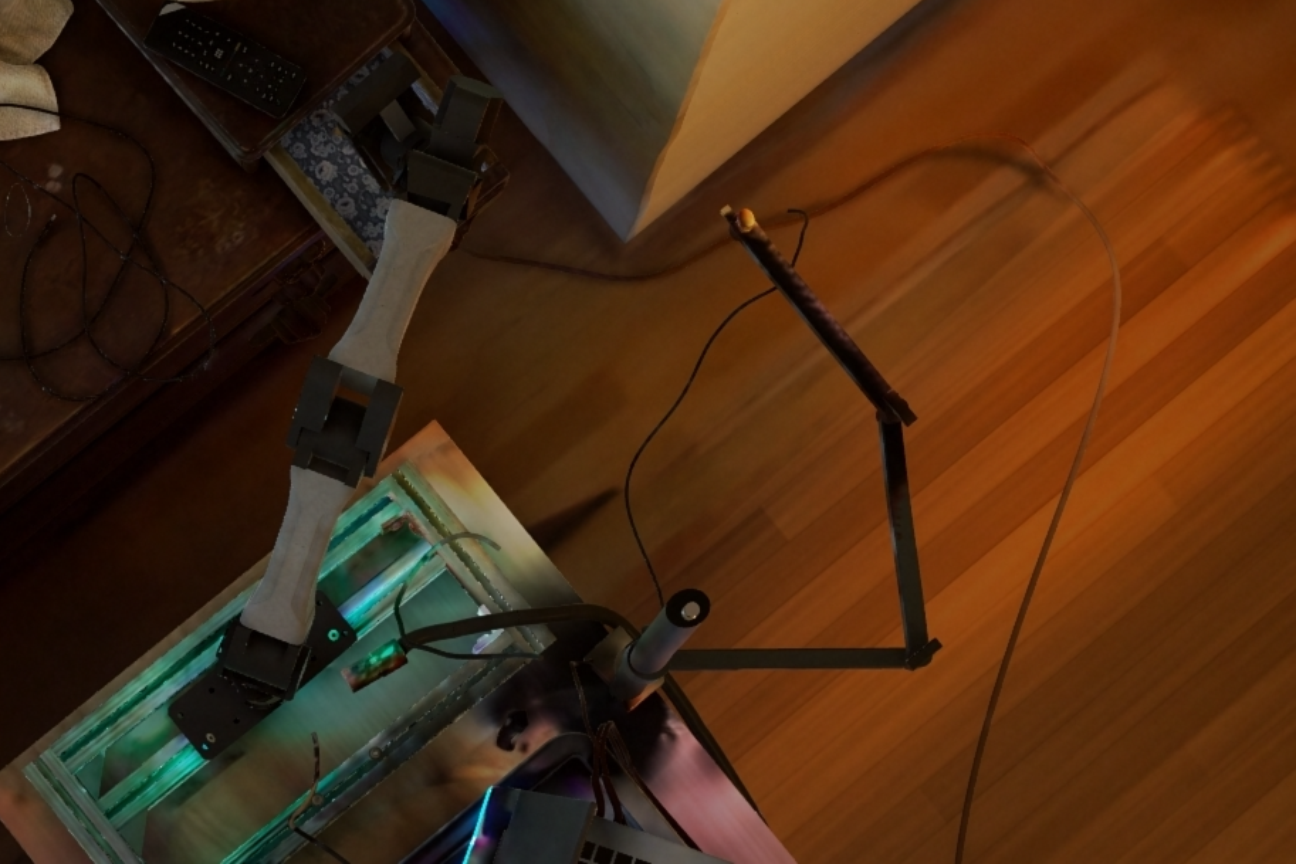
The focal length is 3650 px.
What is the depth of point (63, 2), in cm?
380.8
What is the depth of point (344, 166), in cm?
377.5
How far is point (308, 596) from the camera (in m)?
3.539
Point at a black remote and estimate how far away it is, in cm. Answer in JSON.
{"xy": [217, 64], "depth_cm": 366.7}
